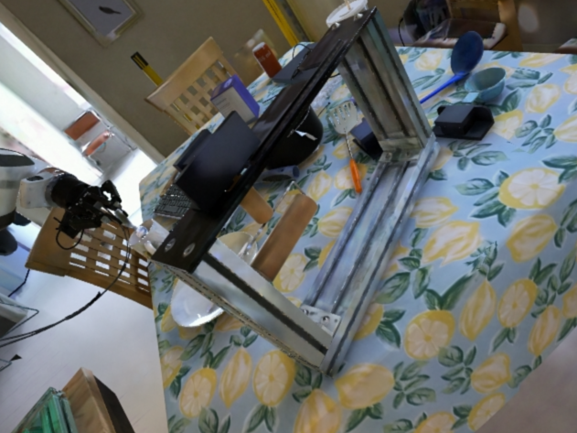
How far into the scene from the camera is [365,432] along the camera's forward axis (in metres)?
0.501

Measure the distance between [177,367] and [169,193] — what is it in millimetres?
652

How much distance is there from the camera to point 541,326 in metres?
0.551

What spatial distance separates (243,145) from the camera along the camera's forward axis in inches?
15.46

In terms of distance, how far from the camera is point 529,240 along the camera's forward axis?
0.470m

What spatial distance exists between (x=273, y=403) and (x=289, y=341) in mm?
148

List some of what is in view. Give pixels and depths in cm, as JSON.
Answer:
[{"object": "carton box", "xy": [229, 100], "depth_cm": 120.4}, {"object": "chair", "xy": [167, 92], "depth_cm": 165.0}]

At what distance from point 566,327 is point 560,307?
2.28 inches

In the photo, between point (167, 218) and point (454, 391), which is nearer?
point (454, 391)

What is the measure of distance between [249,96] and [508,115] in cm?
87.1

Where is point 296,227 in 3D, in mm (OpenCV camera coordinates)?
(11, 13, 453)

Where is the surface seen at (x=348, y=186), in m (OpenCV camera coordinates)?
(0.120, -0.060, 0.721)

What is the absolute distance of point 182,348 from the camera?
69.8 cm

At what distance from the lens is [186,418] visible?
1.904 feet

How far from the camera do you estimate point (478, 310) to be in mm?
486

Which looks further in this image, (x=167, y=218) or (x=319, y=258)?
(x=167, y=218)

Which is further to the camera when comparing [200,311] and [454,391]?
[200,311]

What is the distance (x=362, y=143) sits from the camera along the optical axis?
723mm
